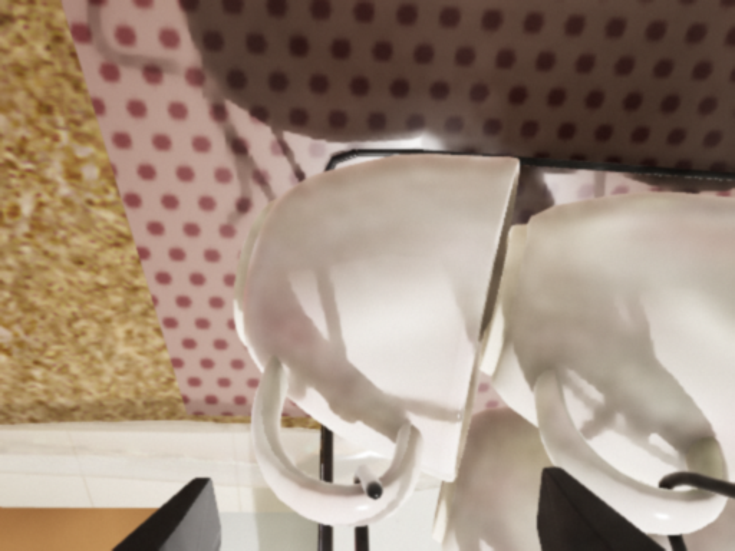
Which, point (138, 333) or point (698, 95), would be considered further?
point (138, 333)

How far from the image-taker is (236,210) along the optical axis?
241 mm

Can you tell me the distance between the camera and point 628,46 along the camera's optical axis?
21.0 cm

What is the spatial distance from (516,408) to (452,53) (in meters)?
0.12

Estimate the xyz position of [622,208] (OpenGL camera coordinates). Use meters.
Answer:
(0.063, 0.016, -0.148)

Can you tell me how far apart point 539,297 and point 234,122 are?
133mm

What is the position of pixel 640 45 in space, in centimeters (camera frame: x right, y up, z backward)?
(9.6, 8.1, -21.0)

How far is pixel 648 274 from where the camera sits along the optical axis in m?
0.13

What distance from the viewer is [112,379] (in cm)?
29.3

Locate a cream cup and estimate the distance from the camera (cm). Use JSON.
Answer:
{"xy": [335, 313], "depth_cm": 12.2}

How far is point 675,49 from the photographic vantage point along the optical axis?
21.1cm

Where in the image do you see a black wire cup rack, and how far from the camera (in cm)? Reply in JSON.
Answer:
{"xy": [711, 175], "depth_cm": 23.7}

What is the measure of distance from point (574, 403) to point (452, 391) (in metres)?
0.04

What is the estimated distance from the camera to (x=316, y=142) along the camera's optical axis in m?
0.23

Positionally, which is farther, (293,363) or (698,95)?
(698,95)

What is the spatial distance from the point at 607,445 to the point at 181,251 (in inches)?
7.10

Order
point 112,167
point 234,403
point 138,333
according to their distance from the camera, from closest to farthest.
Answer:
point 112,167, point 138,333, point 234,403

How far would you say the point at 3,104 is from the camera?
0.700 ft

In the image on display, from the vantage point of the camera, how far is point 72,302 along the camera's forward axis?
265 millimetres
